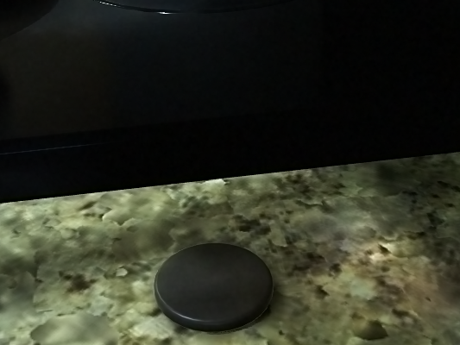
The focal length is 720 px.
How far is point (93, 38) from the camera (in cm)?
48.4
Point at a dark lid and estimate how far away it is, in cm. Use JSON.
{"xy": [190, 296], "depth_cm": 28.4}
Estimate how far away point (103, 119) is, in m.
0.391
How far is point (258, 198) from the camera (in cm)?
34.6
